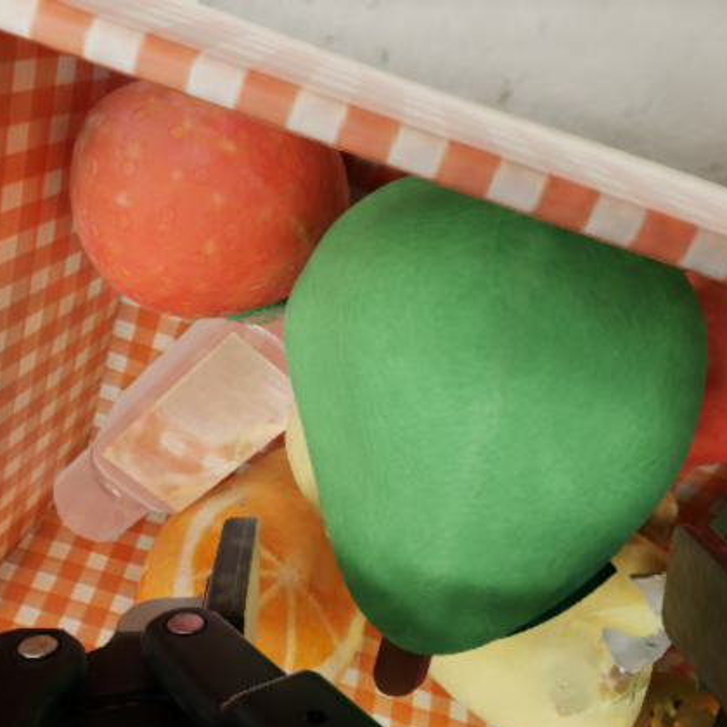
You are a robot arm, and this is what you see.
Do I correct left or right to get aligned with point <585, 670>?
a. right b. left
Answer: a.
What's the approach-axis offset to the small translucent bottle from the fingertips?
a. 3 cm b. 8 cm c. 13 cm d. 4 cm
Answer: a.
the move, not forward, that aims the claw at the small translucent bottle?
a. 5 cm to the right / 3 cm up b. 5 cm to the left / 3 cm down c. 5 cm to the left / 3 cm up d. 5 cm to the right / 3 cm down
Answer: c.
